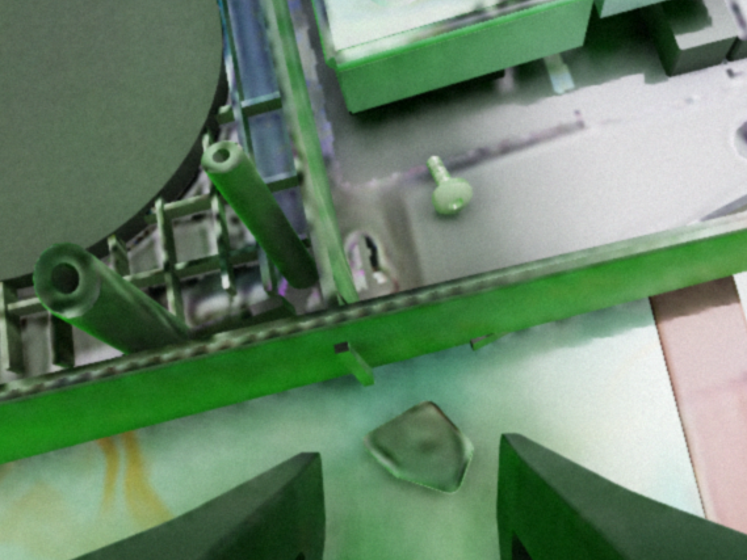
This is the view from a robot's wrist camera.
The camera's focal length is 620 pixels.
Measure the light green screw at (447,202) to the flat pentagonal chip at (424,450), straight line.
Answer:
4.5 cm.
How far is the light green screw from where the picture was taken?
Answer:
11.3 cm.
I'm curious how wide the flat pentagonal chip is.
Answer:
1.7 cm.
